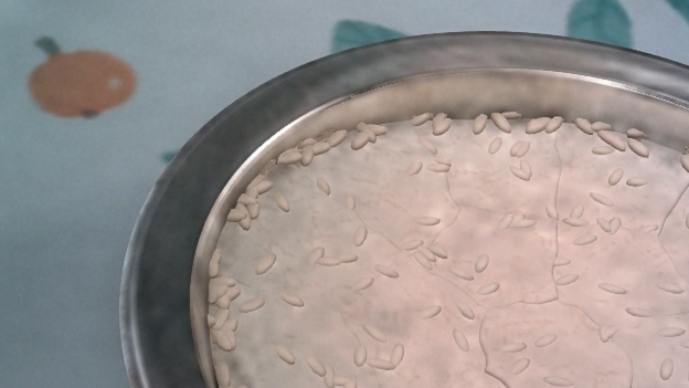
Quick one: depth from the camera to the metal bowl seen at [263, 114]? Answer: roughly 226 millimetres
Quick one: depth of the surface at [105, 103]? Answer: roughly 285 millimetres
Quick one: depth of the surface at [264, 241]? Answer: roughly 212 millimetres
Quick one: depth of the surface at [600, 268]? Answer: roughly 224 millimetres
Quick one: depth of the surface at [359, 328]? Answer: roughly 207 millimetres
